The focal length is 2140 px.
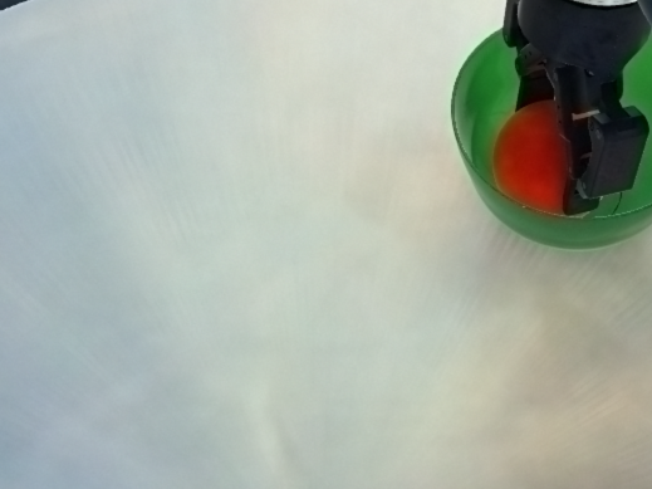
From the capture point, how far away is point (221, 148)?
4.467 ft

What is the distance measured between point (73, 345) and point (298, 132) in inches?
8.06

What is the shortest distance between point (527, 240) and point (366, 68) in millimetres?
165

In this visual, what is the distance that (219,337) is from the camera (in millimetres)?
1290

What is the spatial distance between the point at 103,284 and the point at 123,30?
0.195 m

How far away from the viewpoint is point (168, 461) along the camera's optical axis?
1247mm

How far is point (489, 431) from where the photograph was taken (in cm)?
125.5

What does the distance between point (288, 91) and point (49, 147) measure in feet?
0.519

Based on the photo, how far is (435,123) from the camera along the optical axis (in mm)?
1370

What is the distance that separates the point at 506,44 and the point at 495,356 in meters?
0.187

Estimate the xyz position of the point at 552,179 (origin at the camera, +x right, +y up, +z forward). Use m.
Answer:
(0.133, 0.038, 1.258)

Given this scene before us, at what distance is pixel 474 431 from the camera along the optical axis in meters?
1.255

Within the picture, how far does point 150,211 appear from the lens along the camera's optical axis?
4.388ft

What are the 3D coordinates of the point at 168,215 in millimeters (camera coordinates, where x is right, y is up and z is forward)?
(-98, 18, 1336)

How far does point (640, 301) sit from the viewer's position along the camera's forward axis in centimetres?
130.0

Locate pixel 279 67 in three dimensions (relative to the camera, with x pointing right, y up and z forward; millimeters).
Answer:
(-30, 115, 1395)

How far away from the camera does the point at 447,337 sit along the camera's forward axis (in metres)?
1.288
